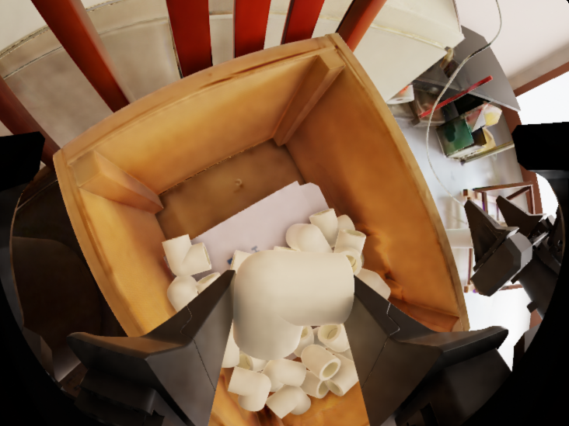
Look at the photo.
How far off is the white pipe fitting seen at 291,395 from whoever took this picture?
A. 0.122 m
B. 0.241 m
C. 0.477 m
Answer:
B.
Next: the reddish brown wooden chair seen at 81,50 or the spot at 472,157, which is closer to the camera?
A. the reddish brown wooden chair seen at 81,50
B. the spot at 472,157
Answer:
A.
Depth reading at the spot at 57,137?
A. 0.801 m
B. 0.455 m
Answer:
B.
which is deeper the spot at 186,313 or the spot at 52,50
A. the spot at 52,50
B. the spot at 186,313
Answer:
A.
